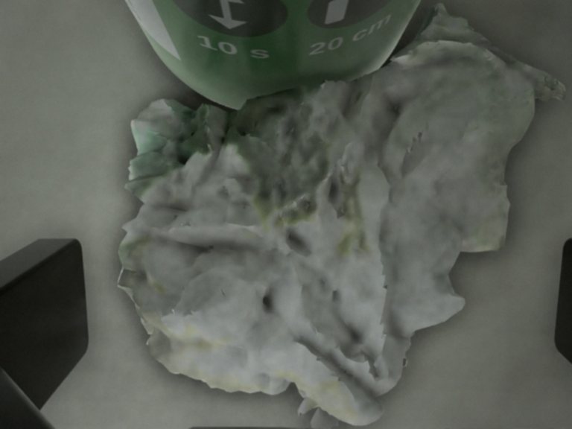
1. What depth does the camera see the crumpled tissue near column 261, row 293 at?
Estimated at 0.112 meters.
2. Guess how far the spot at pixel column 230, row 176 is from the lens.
0.116 meters.
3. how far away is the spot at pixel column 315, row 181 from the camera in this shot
The depth is 0.107 meters.
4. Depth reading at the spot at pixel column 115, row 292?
Close to 0.136 meters.
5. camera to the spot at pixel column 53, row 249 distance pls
I'd say 0.095 meters.
